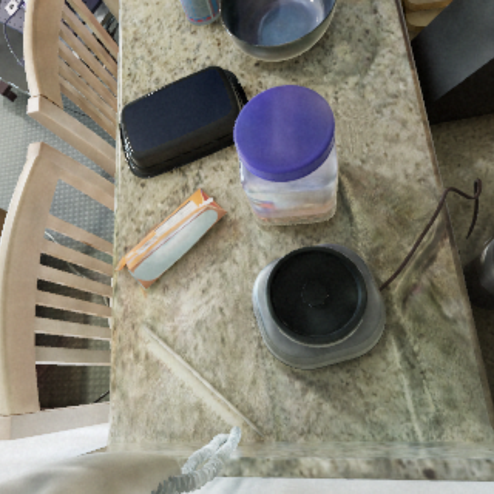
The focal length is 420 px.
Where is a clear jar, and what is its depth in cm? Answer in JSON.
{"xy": [314, 195], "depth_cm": 50.5}
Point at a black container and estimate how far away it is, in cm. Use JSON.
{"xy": [148, 144], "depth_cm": 67.5}
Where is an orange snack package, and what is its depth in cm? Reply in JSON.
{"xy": [170, 249], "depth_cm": 61.0}
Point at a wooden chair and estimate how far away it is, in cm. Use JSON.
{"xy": [19, 420], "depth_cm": 58.8}
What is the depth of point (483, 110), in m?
0.677
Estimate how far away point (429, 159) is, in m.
0.586
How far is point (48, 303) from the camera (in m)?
0.718
